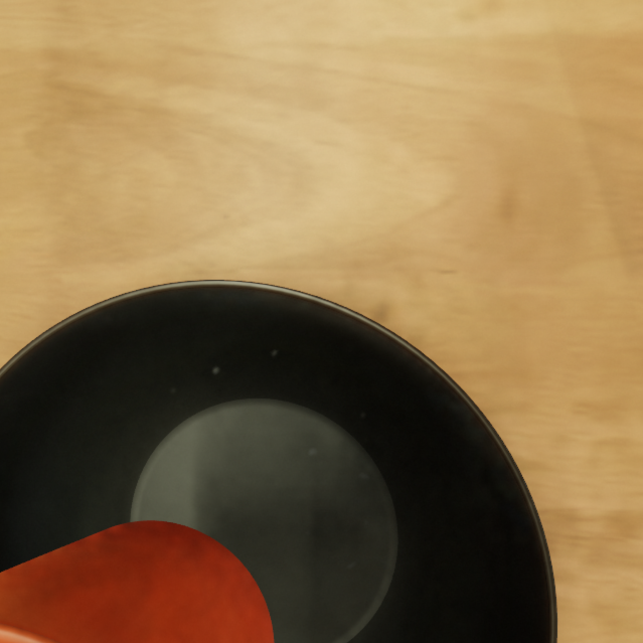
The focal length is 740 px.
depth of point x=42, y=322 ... 26.4 cm.
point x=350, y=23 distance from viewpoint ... 24.8 cm.
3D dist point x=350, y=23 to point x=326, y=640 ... 20.8 cm.
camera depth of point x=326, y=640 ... 25.0 cm.
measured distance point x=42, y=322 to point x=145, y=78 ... 9.4 cm.
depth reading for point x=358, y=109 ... 24.8 cm.
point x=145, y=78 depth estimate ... 25.6 cm.
